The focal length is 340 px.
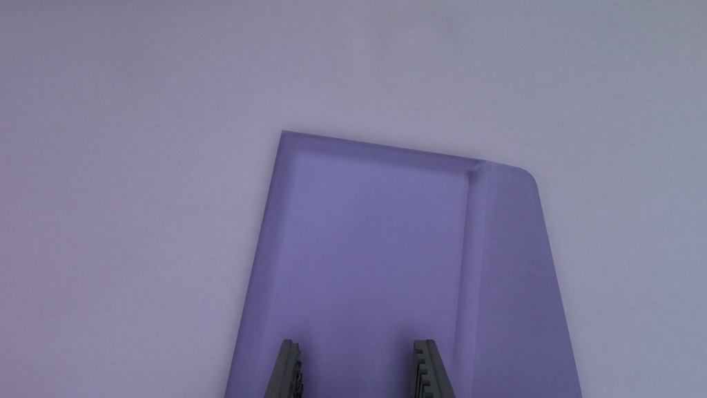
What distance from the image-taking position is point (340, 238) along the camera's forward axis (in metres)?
0.156

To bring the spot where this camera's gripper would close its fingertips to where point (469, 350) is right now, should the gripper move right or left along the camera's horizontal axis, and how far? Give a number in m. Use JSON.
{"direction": "right", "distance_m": 0.051}

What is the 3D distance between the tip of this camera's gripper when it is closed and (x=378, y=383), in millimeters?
30

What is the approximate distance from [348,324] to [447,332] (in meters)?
0.043

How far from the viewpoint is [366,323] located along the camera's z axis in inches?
5.84

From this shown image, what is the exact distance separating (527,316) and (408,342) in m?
0.059

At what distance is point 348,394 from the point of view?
0.467 feet

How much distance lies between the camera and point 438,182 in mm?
161

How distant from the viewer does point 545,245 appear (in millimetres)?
165

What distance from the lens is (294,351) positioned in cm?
11.3

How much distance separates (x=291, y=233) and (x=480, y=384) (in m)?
0.109

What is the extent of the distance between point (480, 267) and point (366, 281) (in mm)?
57

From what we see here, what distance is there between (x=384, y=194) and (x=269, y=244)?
0.059 m

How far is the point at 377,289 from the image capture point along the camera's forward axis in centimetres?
15.1

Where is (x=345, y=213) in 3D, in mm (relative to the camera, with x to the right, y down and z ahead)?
(-4, 7, 159)

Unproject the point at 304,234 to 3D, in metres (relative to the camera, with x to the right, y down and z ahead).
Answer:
(-0.023, 0.017, 0.157)

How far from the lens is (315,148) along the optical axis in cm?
16.7

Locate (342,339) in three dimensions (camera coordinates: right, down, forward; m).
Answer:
(-0.005, 0.061, 0.147)

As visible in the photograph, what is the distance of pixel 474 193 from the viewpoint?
170 mm

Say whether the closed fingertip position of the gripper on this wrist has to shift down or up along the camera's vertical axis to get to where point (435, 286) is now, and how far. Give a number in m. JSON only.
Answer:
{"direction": "up", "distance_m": 0.021}

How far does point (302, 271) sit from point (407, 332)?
0.176 feet

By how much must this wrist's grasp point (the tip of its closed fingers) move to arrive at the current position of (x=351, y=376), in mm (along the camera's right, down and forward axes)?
(-3, 16, 23)
